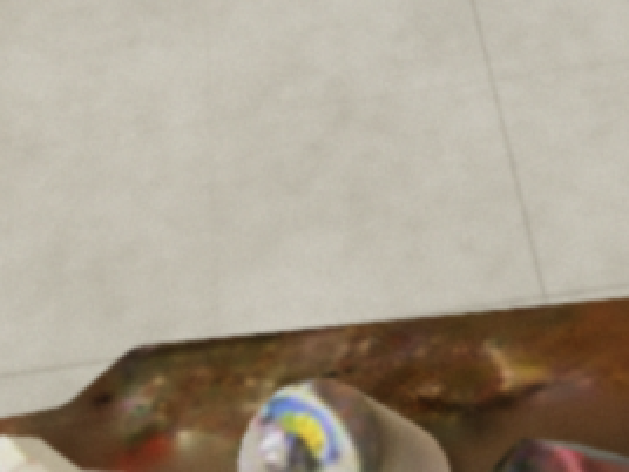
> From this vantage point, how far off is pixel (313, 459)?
Maybe 52.0 cm.
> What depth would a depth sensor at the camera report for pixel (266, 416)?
About 53.8 cm from the camera.
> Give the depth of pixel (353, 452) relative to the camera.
I'd say 51.3 cm.
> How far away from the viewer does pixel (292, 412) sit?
53.3 cm or so.
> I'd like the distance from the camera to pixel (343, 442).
Looks like 51.6 cm.
